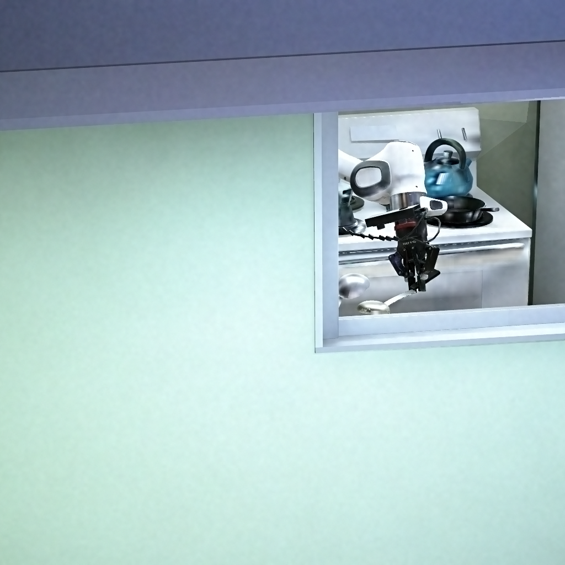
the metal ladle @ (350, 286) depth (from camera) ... 3.45 metres
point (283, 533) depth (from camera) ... 3.12 metres
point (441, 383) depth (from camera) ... 3.09 metres
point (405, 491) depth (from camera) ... 3.14 metres
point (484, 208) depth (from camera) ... 5.04 metres
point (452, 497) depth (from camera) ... 3.17 metres
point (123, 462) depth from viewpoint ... 3.02 metres
